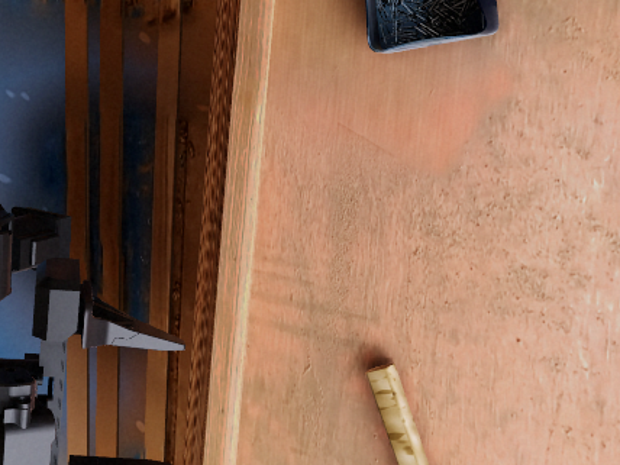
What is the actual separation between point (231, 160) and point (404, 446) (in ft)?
1.017

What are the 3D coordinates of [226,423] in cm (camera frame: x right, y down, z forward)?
(-8.4, 19.2, 100.6)

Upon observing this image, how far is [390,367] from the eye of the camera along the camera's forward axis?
0.907 m

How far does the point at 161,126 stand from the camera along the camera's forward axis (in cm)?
133.4

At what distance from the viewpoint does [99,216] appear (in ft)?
4.618

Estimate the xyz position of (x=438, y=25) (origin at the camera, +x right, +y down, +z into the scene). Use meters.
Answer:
(0.108, -0.175, 0.848)

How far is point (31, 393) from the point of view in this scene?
576mm

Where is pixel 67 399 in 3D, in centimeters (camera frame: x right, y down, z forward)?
(-36.5, 25.1, 148.6)

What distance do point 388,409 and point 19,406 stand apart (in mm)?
420

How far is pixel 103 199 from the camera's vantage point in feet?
4.591

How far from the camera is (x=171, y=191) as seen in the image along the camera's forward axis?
1341 mm

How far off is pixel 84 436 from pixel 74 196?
36.2cm

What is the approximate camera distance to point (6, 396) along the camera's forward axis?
0.569 meters

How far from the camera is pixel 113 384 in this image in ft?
4.719

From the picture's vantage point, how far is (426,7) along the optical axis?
852mm
